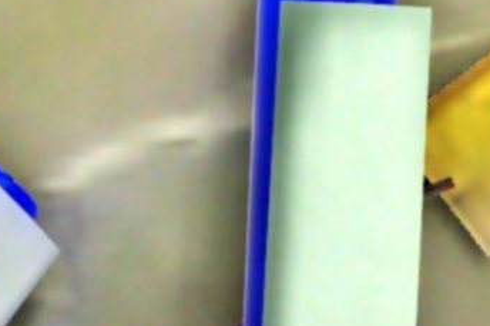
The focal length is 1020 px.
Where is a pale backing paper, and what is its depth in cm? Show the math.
Pixel: (363, 212)
Opposite edges: (269, 198), (421, 207)
Apparent span = √((421 − 269)² + (207 − 198)²) = 152 px
Real span ≈ 1.8 cm
Distance from the camera = focal length × real span / apparent span = 1020 × 1.8 / 152 = 12.1 cm
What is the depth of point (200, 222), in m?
0.146
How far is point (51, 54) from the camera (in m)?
0.148
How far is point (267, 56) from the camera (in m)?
0.132
